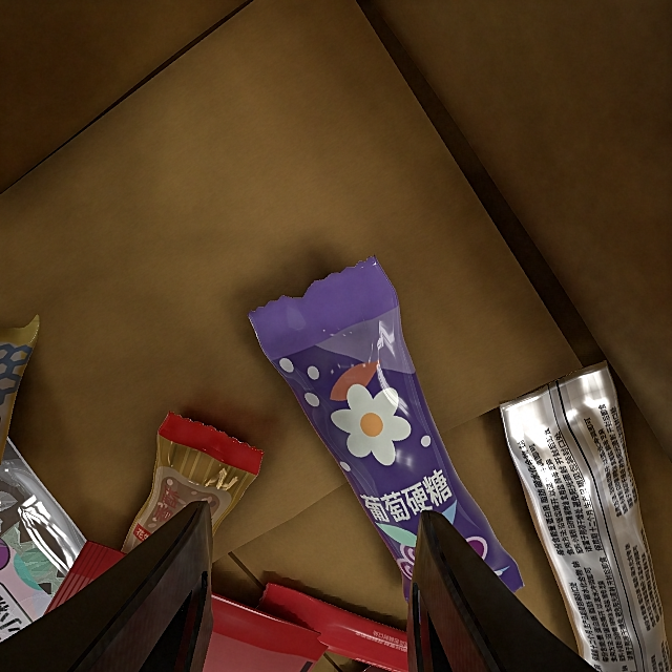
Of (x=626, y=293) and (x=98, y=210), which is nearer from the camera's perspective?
(x=626, y=293)

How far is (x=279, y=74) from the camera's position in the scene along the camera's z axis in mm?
126

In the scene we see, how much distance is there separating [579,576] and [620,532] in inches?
0.72

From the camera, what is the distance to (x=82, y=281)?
0.138 meters

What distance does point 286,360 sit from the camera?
122 millimetres

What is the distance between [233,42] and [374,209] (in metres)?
0.055

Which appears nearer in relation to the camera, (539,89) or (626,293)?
(539,89)

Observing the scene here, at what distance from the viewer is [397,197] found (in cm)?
13.1

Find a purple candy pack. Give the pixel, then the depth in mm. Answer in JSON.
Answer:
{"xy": [353, 415], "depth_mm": 120}

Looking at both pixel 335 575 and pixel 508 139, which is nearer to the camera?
pixel 508 139

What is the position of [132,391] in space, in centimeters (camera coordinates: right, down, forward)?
(-6.0, 1.6, 14.6)

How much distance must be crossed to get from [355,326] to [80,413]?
89 mm

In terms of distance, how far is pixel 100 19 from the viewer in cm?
9.9

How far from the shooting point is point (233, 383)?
146mm

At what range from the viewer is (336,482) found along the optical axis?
153 millimetres

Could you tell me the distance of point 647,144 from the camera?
0.072 metres

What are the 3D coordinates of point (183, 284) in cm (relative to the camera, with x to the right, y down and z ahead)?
(-4.3, -1.5, 13.9)

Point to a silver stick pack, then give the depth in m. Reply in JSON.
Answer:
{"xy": [572, 499], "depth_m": 0.142}

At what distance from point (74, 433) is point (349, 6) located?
14.0 cm
